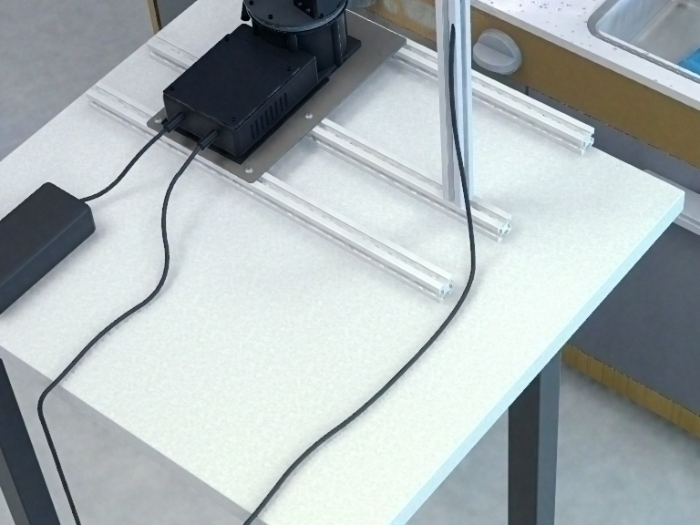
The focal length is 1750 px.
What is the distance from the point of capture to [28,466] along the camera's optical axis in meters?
1.801

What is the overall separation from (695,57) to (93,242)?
0.692 m

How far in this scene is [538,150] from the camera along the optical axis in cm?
160.2

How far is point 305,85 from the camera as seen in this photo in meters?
1.620

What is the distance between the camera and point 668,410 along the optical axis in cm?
212.0

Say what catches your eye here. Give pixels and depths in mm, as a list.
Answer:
- control knob (487, 52): 1875 mm
- power supply (38, 231): 1532 mm

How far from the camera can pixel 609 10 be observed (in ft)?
5.979

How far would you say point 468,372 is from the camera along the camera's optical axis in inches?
56.77

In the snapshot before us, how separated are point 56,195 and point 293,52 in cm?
25.6

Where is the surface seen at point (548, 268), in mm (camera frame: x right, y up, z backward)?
(171, -5, -1509)

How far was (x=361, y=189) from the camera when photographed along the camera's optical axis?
1586 mm

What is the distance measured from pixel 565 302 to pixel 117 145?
1.495 feet

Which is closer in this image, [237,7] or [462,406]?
[462,406]

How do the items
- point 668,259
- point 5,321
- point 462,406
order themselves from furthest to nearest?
point 668,259, point 5,321, point 462,406

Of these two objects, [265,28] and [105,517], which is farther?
[105,517]

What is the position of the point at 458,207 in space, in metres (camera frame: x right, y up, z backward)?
(0.096, 0.048, -1.536)

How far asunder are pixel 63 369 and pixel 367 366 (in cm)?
25.7

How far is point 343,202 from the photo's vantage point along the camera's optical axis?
1.576m
